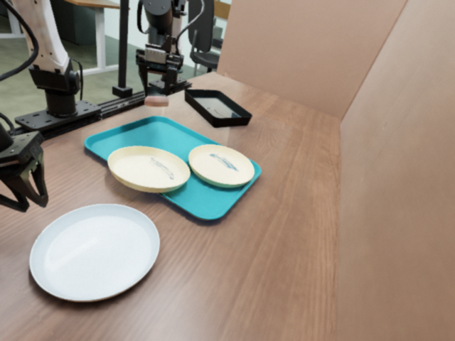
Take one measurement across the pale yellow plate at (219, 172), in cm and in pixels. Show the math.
Physical size ≈ 18.1 cm
Edge pixels: (189, 155), (252, 176)
Size in pixels = sqrt((252 - 189)^2 + (176 - 155)^2) = 66 px
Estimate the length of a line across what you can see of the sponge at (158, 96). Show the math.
Physical size ≈ 4.5 cm
Edge pixels: (147, 96), (167, 97)
Size in pixels = sqrt((167 - 147)^2 + (97 - 96)^2) = 20 px
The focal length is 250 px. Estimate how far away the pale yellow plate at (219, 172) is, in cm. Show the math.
Depth = focal length * physical size / size in pixels = 250 * 18.1 / 66 = 68.6 cm
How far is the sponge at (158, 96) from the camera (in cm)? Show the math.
Depth = focal length * physical size / size in pixels = 250 * 4.5 / 20 = 56.2 cm
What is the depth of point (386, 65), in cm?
90.9
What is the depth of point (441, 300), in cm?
23.7
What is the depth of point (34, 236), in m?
0.411
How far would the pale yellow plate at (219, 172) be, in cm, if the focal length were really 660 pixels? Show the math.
Depth = focal length * physical size / size in pixels = 660 * 18.1 / 66 = 181.0 cm
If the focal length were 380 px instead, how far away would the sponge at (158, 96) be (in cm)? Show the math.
Depth = focal length * physical size / size in pixels = 380 * 4.5 / 20 = 85.5 cm
